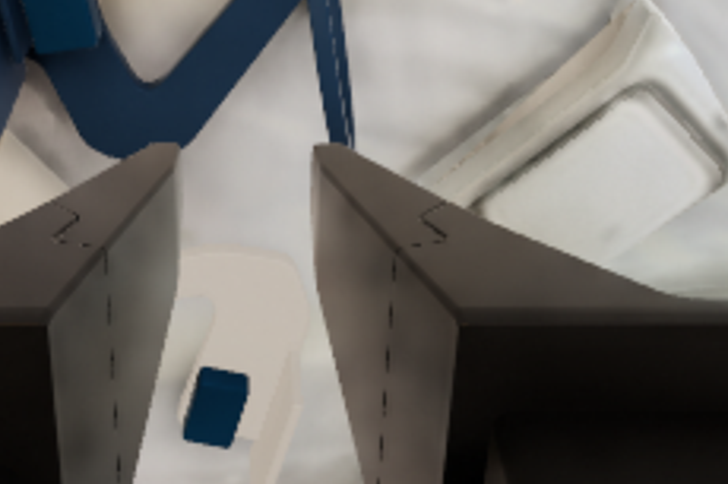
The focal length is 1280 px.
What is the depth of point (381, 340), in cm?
13.0
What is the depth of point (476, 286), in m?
0.11
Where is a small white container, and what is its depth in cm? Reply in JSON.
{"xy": [599, 166], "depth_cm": 27.4}
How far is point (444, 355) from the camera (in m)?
0.11
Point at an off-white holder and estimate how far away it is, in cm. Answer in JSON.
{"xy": [251, 311], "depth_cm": 31.2}
